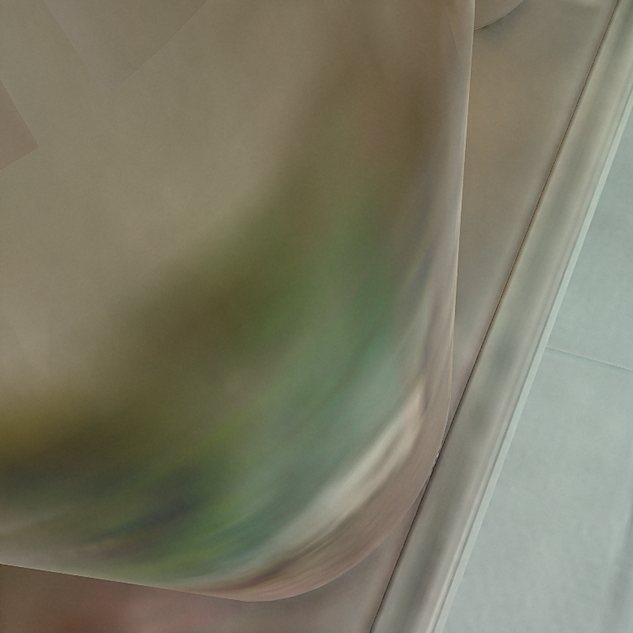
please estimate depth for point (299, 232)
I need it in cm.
8.1
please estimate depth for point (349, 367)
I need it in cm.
11.1
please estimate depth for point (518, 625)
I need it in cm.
41.3
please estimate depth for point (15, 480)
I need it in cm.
8.1
